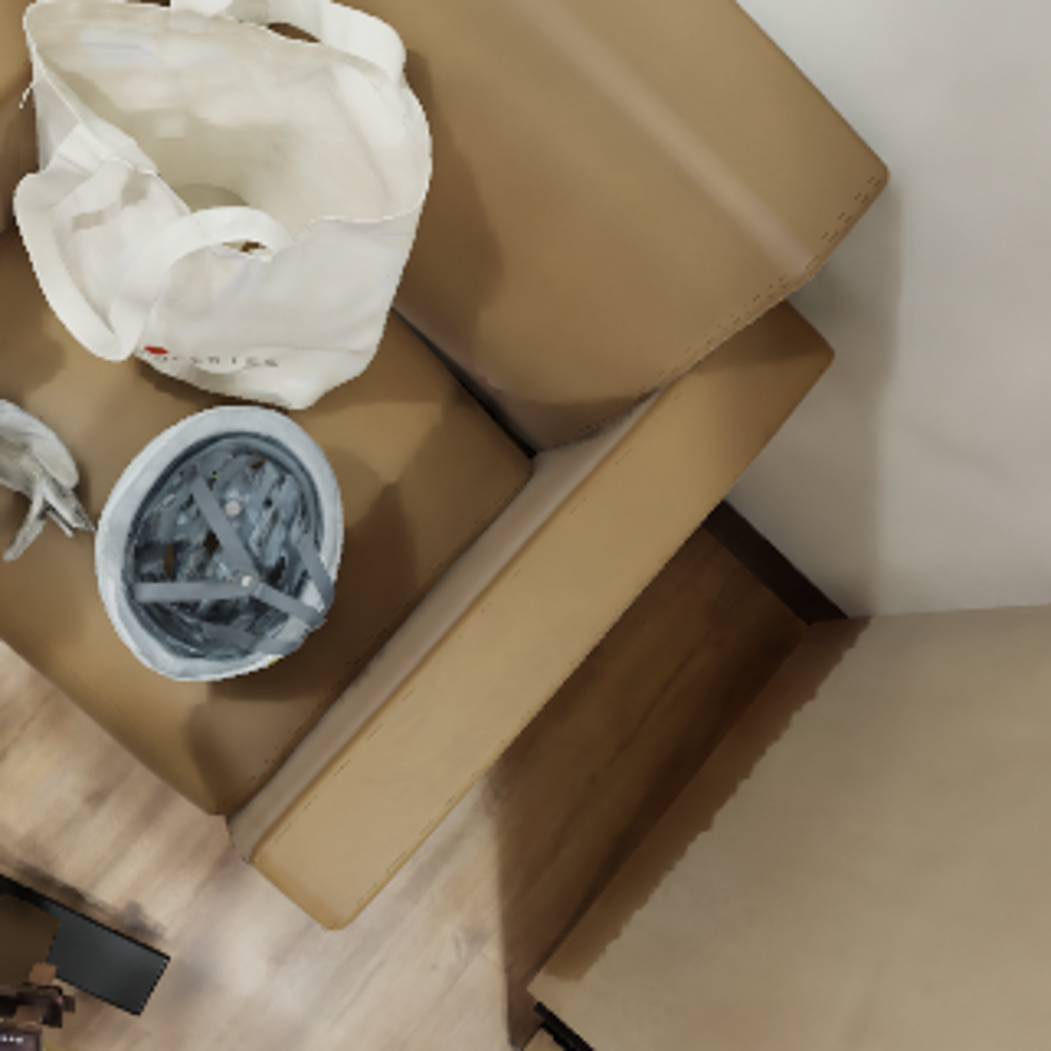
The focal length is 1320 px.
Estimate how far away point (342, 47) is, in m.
1.00
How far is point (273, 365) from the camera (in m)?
1.24
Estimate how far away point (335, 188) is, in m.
1.18
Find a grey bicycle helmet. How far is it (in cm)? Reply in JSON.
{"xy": [204, 613], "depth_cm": 124.6}
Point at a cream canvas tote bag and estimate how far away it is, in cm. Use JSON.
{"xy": [283, 129], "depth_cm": 115.4}
